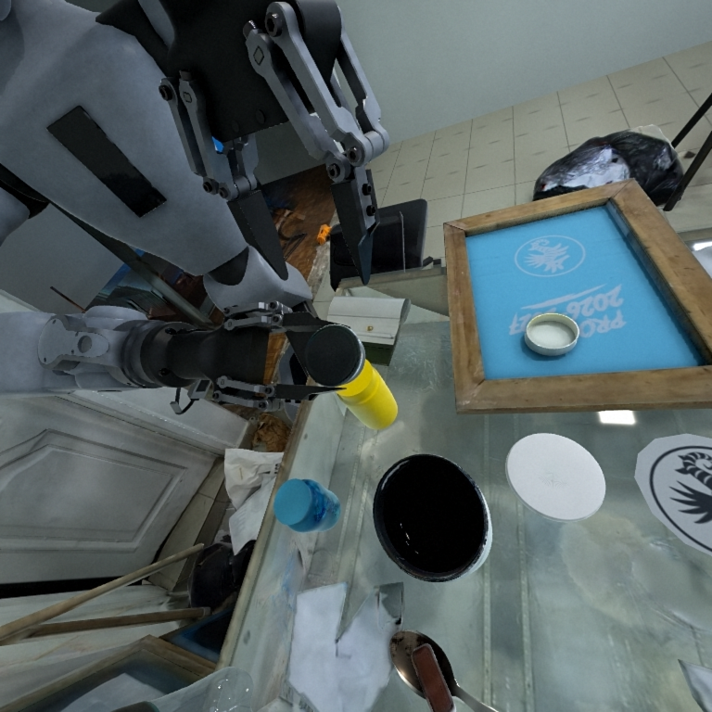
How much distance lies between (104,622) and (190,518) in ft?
1.632

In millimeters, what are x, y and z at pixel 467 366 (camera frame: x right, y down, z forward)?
(152, 15, 391)

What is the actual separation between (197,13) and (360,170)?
0.084 meters

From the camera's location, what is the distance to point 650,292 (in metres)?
0.372

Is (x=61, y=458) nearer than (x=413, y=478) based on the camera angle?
No

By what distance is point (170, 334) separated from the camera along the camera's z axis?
0.940ft

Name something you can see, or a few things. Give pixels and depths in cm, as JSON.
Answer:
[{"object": "white rag", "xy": [336, 680], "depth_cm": 28.2}, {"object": "small blue jar", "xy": [306, 512], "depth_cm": 29.6}]

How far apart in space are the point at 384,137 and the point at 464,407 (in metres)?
0.312

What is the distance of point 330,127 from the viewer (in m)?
0.113

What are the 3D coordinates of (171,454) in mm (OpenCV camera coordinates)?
(-752, 402, 1168)

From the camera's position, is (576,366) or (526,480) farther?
(576,366)

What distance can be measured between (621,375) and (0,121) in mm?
868

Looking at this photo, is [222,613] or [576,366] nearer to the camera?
[576,366]

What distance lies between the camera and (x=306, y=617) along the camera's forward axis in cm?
31.7

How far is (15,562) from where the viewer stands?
2.749 feet

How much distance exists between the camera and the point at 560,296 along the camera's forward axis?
415 mm

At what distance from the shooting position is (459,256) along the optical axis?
1.659ft

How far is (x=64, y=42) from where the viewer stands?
15.47 inches
